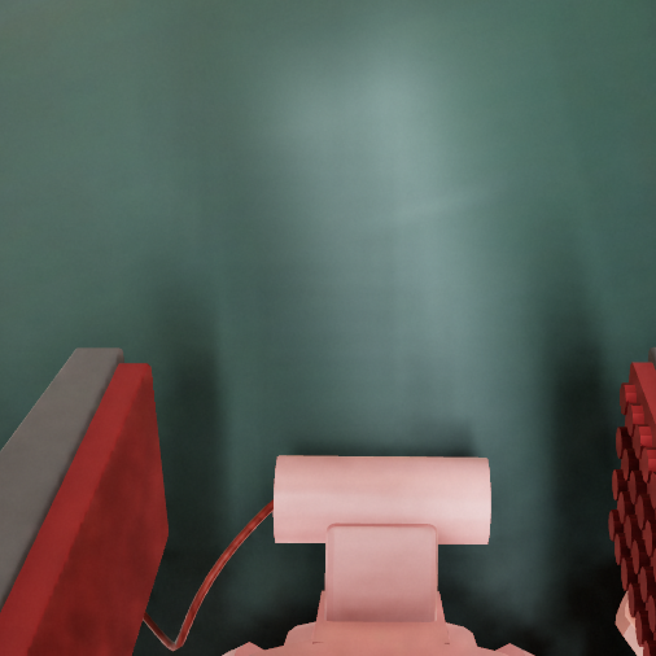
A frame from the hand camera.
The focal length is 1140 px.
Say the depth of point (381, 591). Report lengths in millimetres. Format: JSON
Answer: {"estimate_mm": 141}
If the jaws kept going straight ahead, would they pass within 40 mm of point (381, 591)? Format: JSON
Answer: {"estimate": true}
